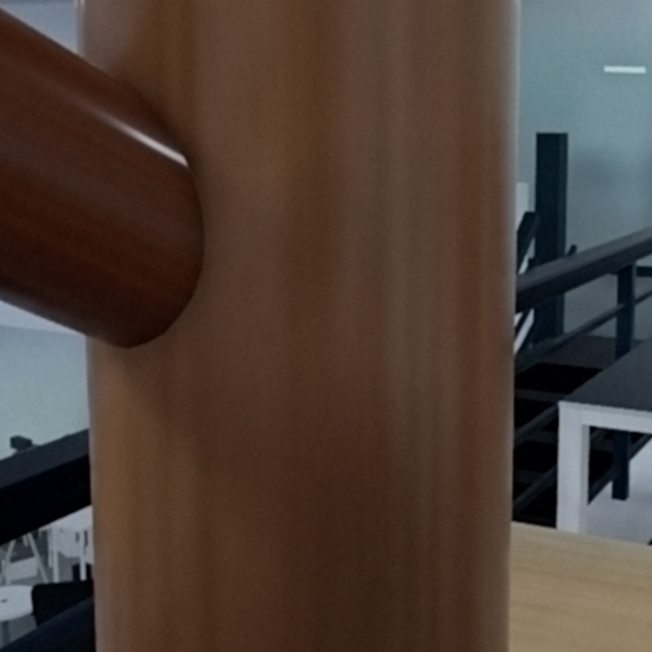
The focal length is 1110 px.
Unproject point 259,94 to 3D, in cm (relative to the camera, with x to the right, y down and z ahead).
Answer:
(-0.4, -1.4, 6.9)

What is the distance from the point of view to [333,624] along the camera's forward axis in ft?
0.247

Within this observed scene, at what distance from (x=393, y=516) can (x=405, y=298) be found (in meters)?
0.015

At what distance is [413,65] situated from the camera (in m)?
0.070

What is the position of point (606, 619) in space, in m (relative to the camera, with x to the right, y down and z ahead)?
(0.386, 0.403, 1.514)

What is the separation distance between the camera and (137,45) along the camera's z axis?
7.2 centimetres

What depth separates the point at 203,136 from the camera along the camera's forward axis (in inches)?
2.76

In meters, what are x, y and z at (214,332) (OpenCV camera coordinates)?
(-0.007, 0.000, 0.072)

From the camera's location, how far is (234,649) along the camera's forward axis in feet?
0.249

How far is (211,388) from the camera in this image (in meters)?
0.073

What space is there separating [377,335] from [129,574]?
2.5 centimetres

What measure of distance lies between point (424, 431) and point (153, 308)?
20 mm

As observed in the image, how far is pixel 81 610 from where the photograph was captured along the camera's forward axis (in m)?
1.516

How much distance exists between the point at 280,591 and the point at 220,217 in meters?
0.025

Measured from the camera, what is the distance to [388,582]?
76 millimetres

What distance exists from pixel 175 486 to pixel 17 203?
22 millimetres

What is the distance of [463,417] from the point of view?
0.077 m
